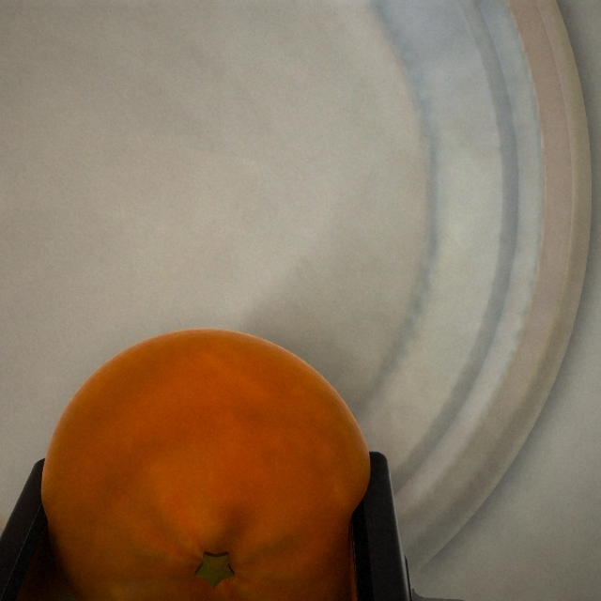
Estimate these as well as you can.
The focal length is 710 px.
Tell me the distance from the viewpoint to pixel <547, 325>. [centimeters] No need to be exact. Maybe 15 centimeters.
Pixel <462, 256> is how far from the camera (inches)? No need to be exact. Close to 6 inches.
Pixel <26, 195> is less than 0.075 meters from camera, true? nope
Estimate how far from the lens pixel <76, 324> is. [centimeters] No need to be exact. Roughly 17 centimeters.
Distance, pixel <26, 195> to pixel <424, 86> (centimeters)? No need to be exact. About 10 centimeters.
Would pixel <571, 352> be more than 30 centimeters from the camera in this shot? nope
